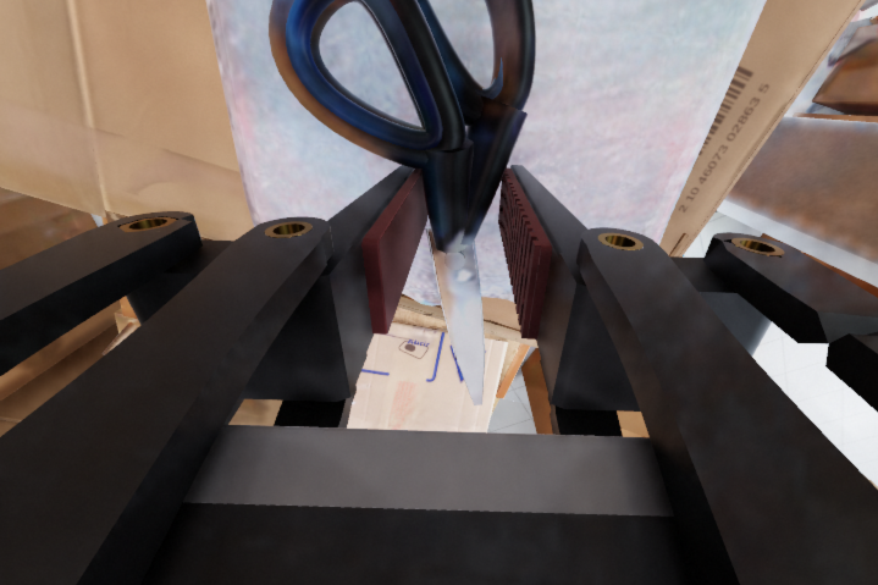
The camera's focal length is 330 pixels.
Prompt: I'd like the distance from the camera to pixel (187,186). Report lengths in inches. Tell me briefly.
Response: Somewhere near 9.6 inches.

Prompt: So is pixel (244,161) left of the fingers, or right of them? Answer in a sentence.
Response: It's left for pixel (244,161).

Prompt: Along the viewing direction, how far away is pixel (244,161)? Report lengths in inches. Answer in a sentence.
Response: It's roughly 6.3 inches from the lens.

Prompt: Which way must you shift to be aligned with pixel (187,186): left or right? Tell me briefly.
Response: Left, judging by the image.

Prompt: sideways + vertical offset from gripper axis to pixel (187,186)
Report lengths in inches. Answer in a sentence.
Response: Move 8.3 inches to the left and 1.1 inches down.

